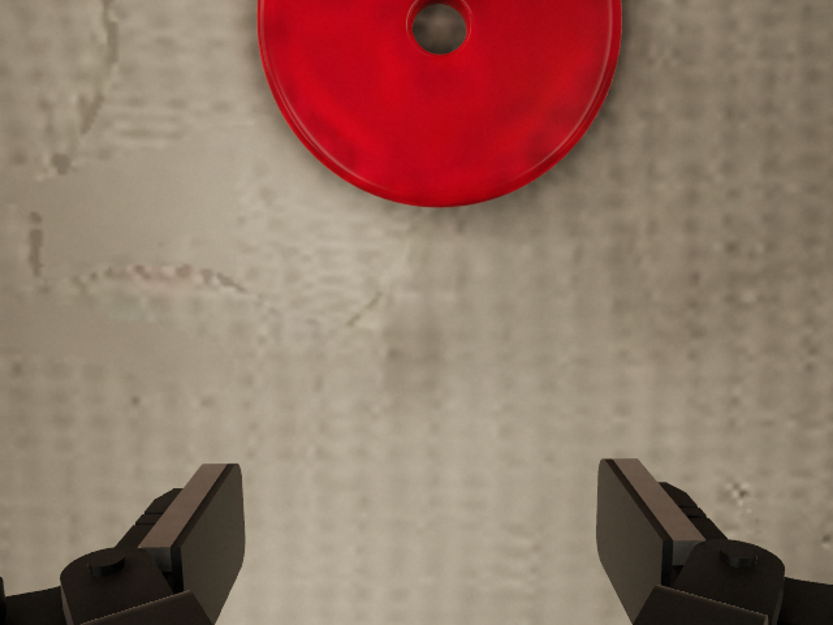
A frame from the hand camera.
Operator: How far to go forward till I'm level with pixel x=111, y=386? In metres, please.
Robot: 0.073 m
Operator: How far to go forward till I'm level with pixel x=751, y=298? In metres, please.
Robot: 0.072 m
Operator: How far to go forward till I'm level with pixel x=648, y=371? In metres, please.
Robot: 0.072 m
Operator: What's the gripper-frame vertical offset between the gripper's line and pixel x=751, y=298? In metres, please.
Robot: up 0.031 m
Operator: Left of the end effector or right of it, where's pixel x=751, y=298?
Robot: right
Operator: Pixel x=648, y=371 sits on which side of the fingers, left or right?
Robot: right
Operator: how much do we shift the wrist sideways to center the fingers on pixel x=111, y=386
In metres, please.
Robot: left 0.094 m
